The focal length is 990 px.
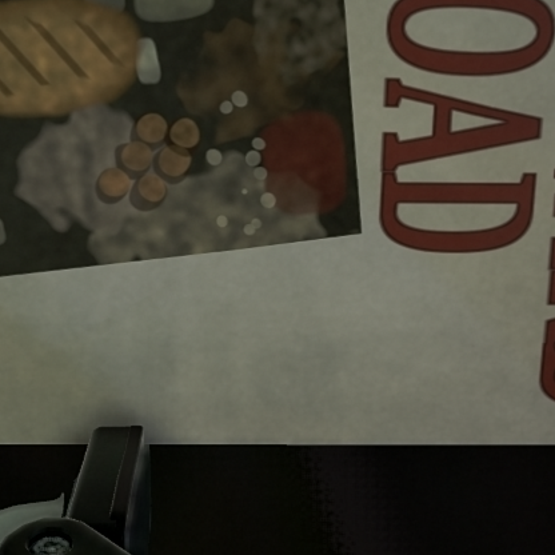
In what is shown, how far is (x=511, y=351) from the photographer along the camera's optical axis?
14.0cm

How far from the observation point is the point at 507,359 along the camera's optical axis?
0.460 feet

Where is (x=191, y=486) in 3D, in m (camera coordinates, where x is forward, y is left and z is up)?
(0.199, 0.017, -0.042)

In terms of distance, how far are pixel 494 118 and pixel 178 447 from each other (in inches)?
3.82

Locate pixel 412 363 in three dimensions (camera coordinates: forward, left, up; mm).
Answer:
(140, -19, -12)

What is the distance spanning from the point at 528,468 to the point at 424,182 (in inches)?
3.45

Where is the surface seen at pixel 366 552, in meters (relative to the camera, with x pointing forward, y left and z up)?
(0.204, -0.018, -0.056)

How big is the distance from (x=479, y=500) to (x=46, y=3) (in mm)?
130

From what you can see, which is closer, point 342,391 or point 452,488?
point 342,391

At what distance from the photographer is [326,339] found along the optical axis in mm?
139

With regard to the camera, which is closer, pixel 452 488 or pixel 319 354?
pixel 319 354

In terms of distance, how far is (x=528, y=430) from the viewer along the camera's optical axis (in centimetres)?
14.3

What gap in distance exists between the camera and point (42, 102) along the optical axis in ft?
0.42

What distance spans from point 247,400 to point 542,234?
0.05 m

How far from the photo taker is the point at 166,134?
0.432 feet

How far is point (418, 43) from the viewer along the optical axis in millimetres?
130

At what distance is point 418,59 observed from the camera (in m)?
0.13

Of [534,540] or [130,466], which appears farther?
[534,540]

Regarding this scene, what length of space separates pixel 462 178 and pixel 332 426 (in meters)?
0.04

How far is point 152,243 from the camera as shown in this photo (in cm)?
13.5

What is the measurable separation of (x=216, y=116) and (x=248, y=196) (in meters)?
0.01
